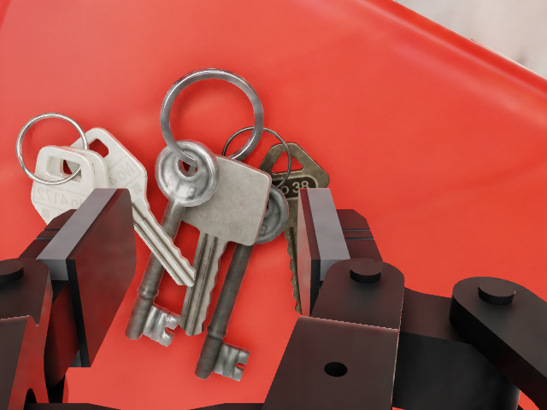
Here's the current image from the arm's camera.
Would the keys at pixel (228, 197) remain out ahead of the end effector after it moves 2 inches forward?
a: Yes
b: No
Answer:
b
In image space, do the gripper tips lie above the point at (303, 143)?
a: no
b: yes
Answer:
a
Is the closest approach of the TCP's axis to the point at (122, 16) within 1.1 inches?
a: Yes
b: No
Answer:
b
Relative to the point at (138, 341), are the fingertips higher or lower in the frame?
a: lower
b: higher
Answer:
b
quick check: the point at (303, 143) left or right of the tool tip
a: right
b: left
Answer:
a
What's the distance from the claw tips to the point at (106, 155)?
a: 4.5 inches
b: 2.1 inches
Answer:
b
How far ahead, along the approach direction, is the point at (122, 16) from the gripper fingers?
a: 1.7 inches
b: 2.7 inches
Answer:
a
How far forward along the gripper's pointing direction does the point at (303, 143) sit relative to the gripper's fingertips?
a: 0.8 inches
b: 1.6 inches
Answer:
b
